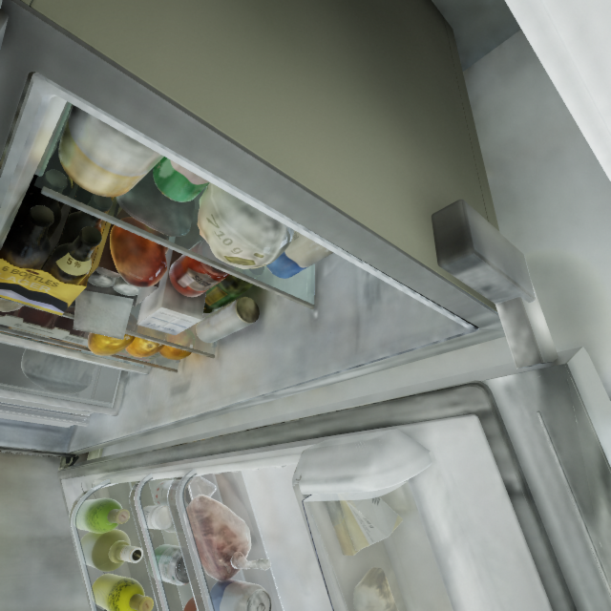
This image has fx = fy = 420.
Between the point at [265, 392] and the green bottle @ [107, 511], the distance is 51.7 cm.
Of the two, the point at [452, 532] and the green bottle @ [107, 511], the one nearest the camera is the point at [452, 532].
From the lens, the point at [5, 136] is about 24.3 cm away.
